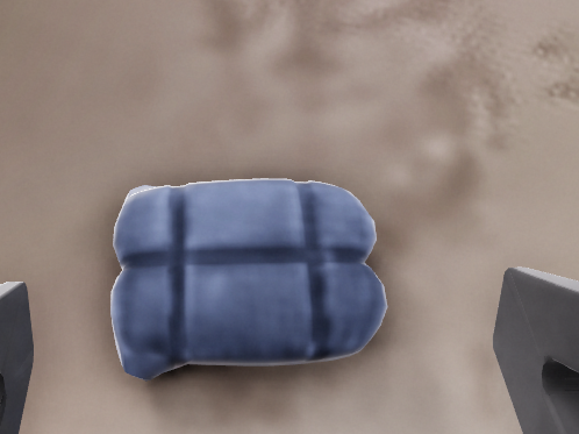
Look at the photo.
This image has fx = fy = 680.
Is the separation between point (474, 141) and the tool tip below 10 cm? Write 1 for yes and 0 for no.
1
Does pointing the jaws straight at point (30, 85) require an upward or a downward shift in the gripper camera image?
Up.
sideways offset point (30, 85) vs gripper
Answer in centimetres.
Left 4.9 cm.
How far does the hand need to go straight ahead to be even with point (30, 85)? Answer in centimetres.
6.5 cm.
